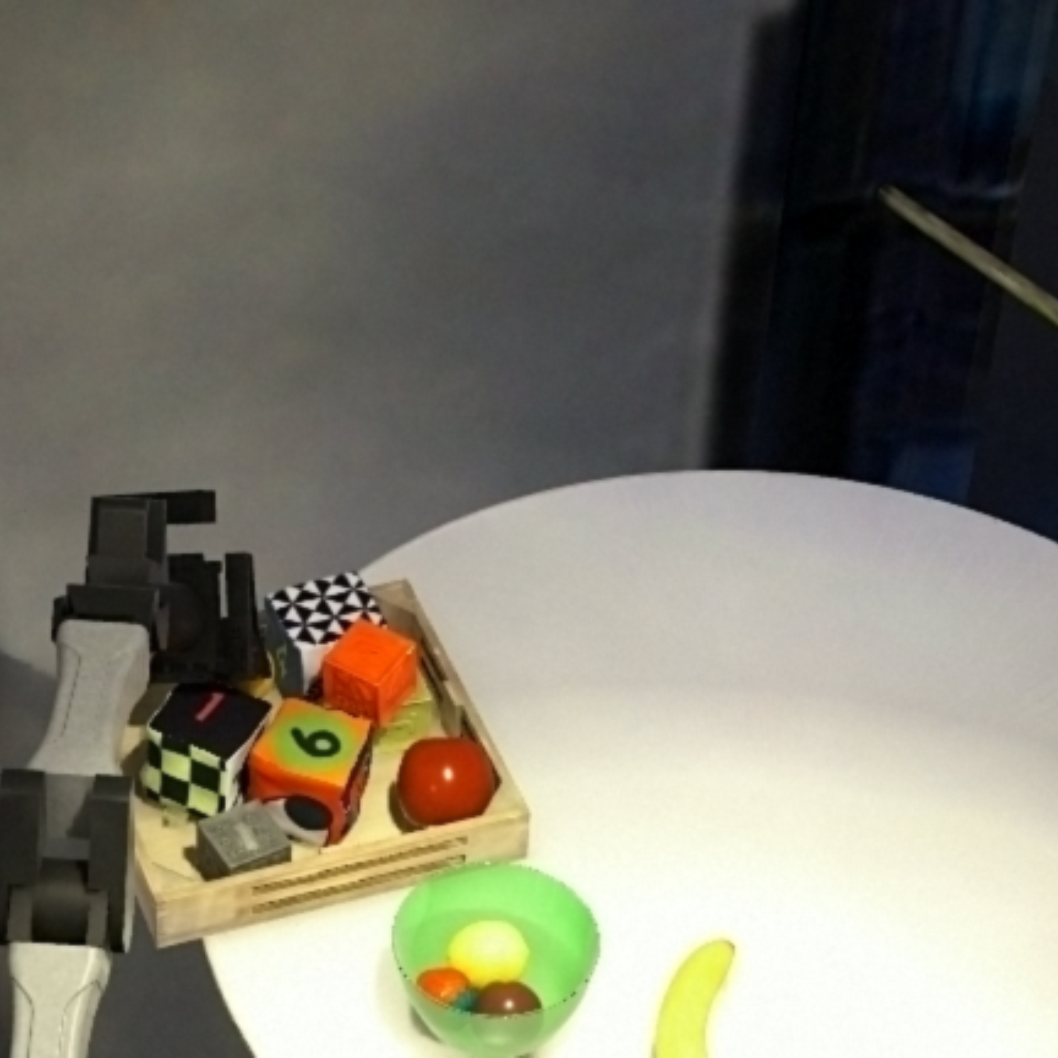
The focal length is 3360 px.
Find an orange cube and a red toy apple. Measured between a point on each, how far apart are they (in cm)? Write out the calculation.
Orange cube: at (304, 743), depth ≈ 260.2 cm
Red toy apple: at (464, 777), depth ≈ 259.0 cm
Gap across the image ≈ 12.5 cm
Depth gap = 260.2 − 259.0 = 1.2 cm
Distance = √(gap across the image² + depth gap²) = √(12.5² + 1.2²) = 12.6 cm
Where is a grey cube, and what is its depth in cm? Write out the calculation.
Location: (243, 836)
Edges: (196, 849), (281, 828)
Size in the image = √((281 − 196)² + (849 − 828)²) = 88 px
Actual size ≈ 7.0 cm
Depth = focal length × actual size / size in the image = 3360 × 7.0 / 88 = 267.3 cm
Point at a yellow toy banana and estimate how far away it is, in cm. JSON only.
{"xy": [699, 966], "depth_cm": 250.1}
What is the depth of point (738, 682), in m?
2.782
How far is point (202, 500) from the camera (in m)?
2.579
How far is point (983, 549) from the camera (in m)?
2.913
